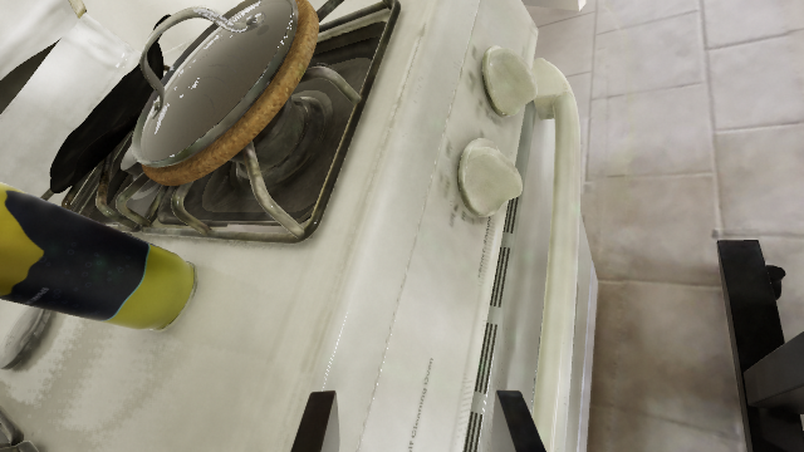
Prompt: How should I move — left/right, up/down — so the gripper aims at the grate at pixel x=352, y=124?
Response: Move the gripper 0.037 m to the left and 0.074 m up.

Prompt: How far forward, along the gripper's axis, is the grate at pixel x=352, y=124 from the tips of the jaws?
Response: Close to 0.170 m.

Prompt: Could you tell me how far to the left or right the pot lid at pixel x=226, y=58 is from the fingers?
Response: Something like 0.127 m to the left.

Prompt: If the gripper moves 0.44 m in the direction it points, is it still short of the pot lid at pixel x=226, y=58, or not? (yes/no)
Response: No

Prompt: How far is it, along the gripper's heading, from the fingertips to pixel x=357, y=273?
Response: 0.078 m in the pointing direction.

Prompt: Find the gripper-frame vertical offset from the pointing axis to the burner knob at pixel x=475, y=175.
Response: Moving 0.043 m up aligns it.

